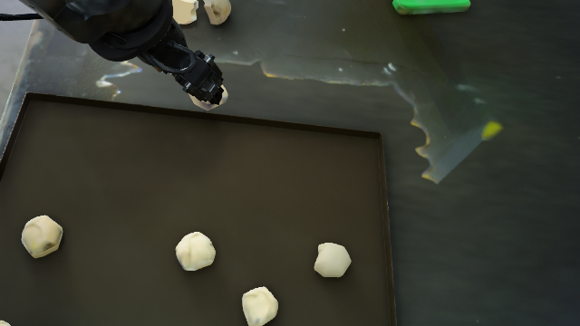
**Question:** In this picture, how far from the camera is the pale rounded chunk at (x=256, y=303), in millimetres?
**Answer:** 607 millimeters

**Question:** Checking: how far is pixel (x=341, y=238) from my camera right now, in millimetres?
**Answer:** 693 millimeters

**Question:** what is distance of pixel (x=62, y=167) to the camera
Report lengths in millimetres.
**Answer:** 692 millimeters

